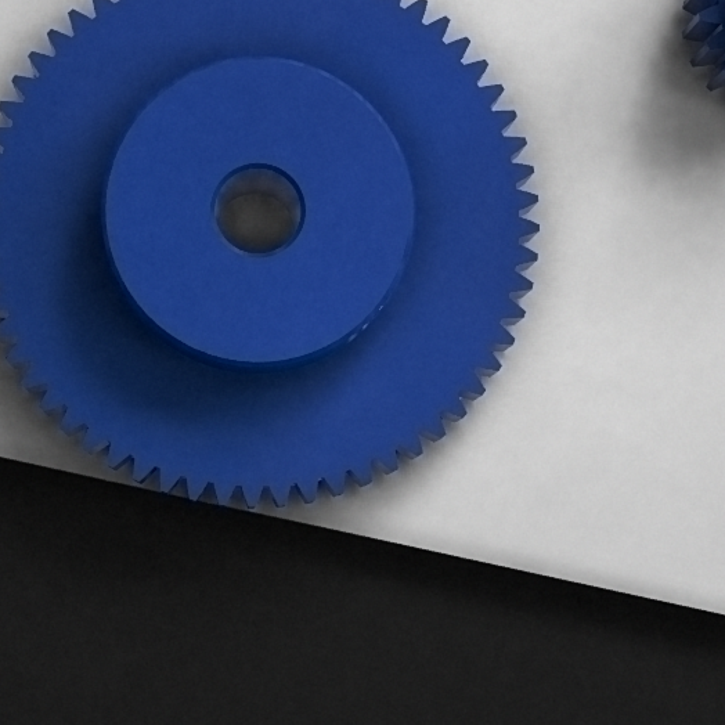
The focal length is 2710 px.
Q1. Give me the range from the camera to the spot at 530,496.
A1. Somewhere near 12.1 inches.

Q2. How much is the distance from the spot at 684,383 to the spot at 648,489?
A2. Just about 0.5 inches.

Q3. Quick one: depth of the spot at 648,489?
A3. Somewhere near 12.1 inches.

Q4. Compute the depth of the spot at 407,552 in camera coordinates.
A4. Its depth is about 12.3 inches.

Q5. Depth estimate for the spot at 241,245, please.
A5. 12.1 inches or so.

